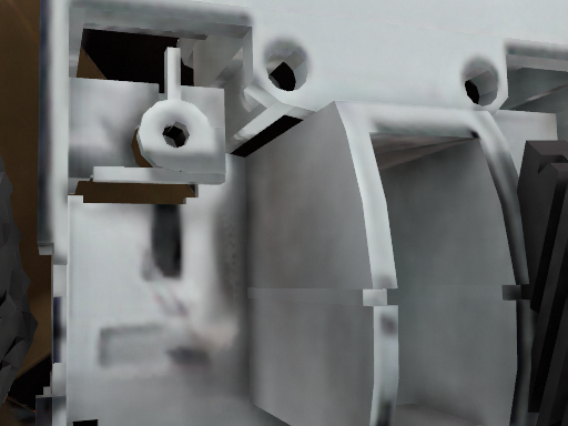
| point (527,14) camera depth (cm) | 8 |
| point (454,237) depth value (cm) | 7 |
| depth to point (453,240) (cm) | 7 |
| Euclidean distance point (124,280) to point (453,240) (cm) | 4 |
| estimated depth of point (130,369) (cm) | 9 |
